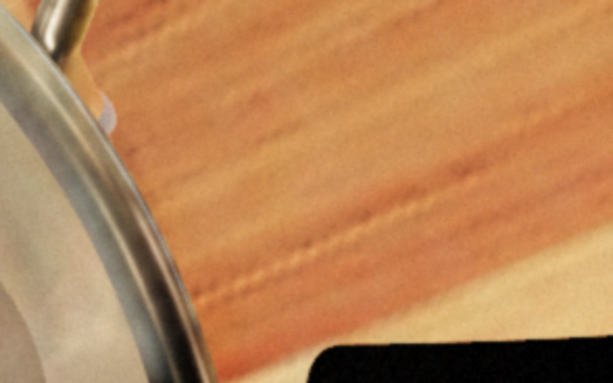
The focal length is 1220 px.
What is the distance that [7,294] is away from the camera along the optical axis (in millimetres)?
109

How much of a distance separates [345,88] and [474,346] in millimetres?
128

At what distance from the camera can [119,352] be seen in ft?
0.338

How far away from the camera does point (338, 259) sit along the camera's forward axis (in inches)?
5.81

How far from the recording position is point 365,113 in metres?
0.145

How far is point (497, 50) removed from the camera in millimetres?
139

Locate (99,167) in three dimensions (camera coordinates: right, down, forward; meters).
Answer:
(-0.012, -0.001, 0.071)

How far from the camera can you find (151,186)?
155mm

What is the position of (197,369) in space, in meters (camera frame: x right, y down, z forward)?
(-0.006, 0.010, 0.071)

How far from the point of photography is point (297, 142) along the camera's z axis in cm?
14.8

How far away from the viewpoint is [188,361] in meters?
0.071

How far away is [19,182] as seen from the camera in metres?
0.104

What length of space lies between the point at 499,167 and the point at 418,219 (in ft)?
0.037

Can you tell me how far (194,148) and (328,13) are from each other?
2.4 centimetres

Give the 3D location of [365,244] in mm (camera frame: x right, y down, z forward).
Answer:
(7, 6, 146)
